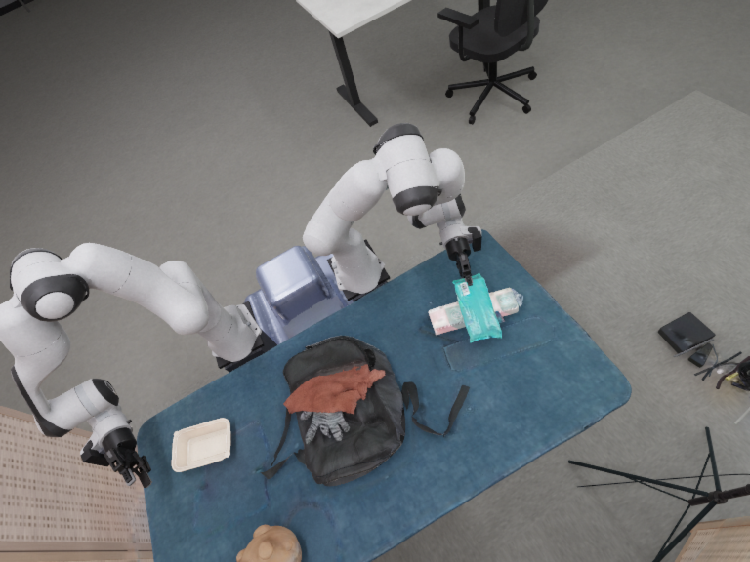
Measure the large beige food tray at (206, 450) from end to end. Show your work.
True span ≈ 19.0 cm
Edges: (172, 453), (230, 436)
Span in the image = √((230 - 172)² + (453 - 436)²) = 60 px
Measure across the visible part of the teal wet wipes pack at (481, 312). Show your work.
True span ≈ 17.5 cm
Edges: (472, 283), (489, 337)
Span in the image = √((489 - 472)² + (337 - 283)²) = 57 px
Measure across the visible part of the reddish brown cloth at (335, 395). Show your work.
True span ≈ 11.7 cm
Edges: (330, 374), (339, 410)
Span in the image = √((339 - 330)² + (410 - 374)²) = 37 px
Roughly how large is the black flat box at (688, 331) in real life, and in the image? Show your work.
True span ≈ 17.1 cm
Edges: (668, 343), (703, 323)
Span in the image = √((703 - 668)² + (343 - 323)²) = 40 px
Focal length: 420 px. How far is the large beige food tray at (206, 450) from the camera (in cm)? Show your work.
Depth = focal length × true span / span in the image = 420 × 19.0 / 60 = 133.0 cm
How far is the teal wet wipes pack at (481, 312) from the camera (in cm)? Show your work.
Depth = focal length × true span / span in the image = 420 × 17.5 / 57 = 128.9 cm
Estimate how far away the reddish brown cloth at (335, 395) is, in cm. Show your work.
Depth = focal length × true span / span in the image = 420 × 11.7 / 37 = 132.8 cm
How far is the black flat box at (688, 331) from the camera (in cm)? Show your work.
Depth = focal length × true span / span in the image = 420 × 17.1 / 40 = 179.6 cm
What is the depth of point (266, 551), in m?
1.019
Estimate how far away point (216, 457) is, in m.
1.304
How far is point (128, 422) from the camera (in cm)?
121.7
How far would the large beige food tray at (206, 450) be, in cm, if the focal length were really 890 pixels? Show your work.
Depth = focal length × true span / span in the image = 890 × 19.0 / 60 = 281.8 cm
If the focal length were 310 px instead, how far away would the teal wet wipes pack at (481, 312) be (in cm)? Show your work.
Depth = focal length × true span / span in the image = 310 × 17.5 / 57 = 95.2 cm
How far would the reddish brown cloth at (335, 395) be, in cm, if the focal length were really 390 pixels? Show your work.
Depth = focal length × true span / span in the image = 390 × 11.7 / 37 = 123.3 cm
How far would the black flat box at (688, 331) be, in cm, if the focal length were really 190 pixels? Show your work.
Depth = focal length × true span / span in the image = 190 × 17.1 / 40 = 81.2 cm
